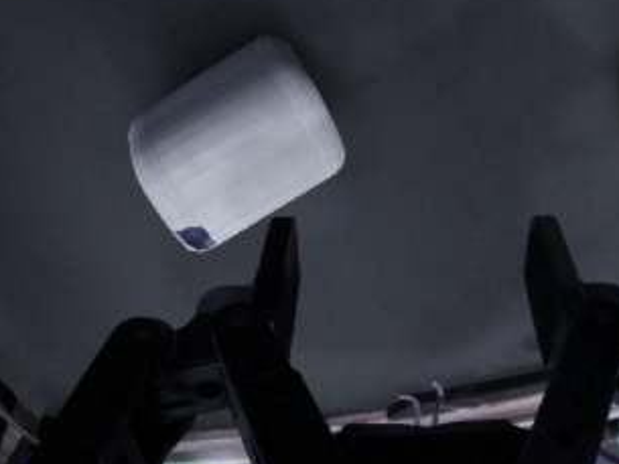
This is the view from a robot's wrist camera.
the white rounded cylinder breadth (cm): 7.7
